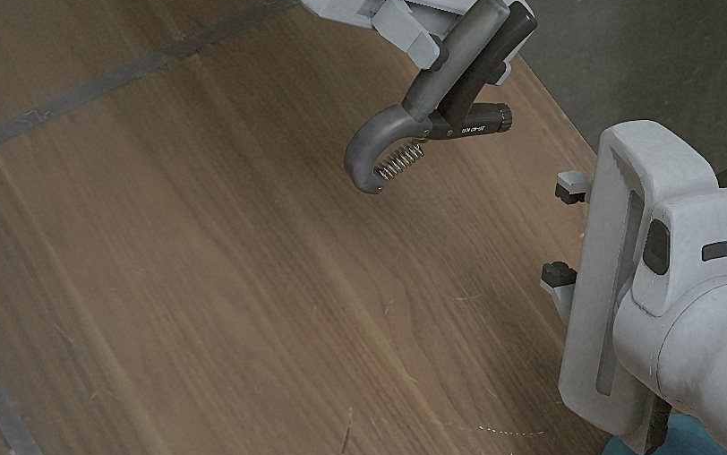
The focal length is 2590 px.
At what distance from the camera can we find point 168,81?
6.620ft

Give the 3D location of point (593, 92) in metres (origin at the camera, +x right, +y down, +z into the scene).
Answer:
(0.245, -0.144, 2.761)

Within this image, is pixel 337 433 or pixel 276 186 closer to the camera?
pixel 337 433

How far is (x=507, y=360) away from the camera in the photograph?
6.057 feet

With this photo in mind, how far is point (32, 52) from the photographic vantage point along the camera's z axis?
6.708 feet

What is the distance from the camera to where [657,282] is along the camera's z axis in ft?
5.084

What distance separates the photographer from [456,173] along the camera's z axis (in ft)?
6.384

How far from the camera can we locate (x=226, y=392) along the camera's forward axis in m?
1.847

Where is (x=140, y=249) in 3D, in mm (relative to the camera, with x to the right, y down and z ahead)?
(-166, 16, 1926)

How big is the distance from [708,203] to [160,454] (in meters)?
0.477

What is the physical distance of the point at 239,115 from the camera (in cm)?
199.3

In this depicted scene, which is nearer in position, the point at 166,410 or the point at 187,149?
the point at 166,410

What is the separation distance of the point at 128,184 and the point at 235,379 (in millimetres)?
198

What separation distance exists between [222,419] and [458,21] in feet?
1.230

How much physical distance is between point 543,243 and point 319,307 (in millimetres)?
172

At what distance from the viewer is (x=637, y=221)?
1.591 m

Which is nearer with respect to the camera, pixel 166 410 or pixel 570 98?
pixel 166 410

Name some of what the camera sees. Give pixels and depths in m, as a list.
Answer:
- hand grip exerciser (413,116): 1.641 m
